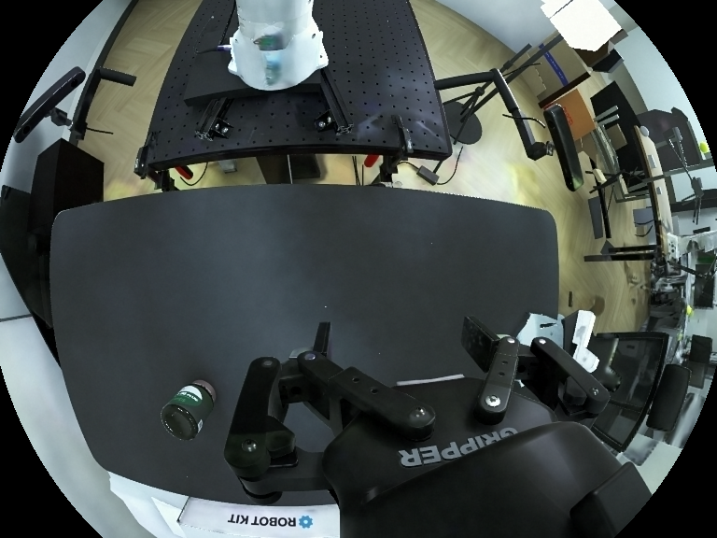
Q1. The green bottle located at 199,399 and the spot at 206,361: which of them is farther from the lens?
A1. the spot at 206,361

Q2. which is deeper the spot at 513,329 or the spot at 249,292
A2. the spot at 513,329

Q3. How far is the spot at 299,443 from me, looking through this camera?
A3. 40.2 cm

